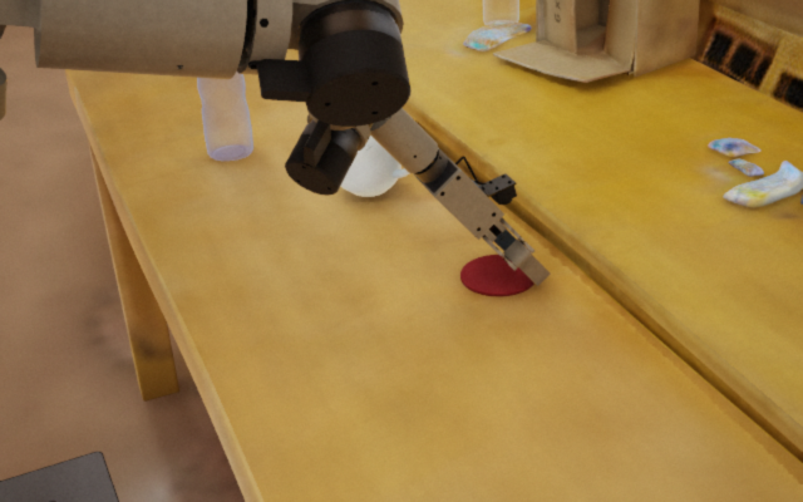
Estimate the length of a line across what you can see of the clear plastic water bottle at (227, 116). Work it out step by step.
True size ≈ 6.7 cm
Edges: (203, 120), (249, 114)
Size in pixels = √((249 - 203)² + (120 - 114)²) = 46 px
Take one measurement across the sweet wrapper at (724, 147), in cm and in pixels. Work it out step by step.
True size ≈ 6.5 cm
Edges: (707, 147), (757, 147)
Size in pixels = 757 - 707 = 50 px
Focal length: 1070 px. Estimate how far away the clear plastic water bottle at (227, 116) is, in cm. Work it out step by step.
Distance from the camera = focal length × true size / size in pixels = 1070 × 6.7 / 46 = 155.8 cm
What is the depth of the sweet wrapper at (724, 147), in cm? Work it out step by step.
Distance from the camera = focal length × true size / size in pixels = 1070 × 6.5 / 50 = 139.1 cm
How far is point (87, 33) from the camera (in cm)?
70.6
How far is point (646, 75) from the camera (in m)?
1.634
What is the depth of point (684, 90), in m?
1.573
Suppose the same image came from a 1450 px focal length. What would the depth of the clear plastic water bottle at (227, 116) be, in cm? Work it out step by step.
Distance from the camera = focal length × true size / size in pixels = 1450 × 6.7 / 46 = 211.2 cm
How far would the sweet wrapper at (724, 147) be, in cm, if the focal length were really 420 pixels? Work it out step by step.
Distance from the camera = focal length × true size / size in pixels = 420 × 6.5 / 50 = 54.6 cm
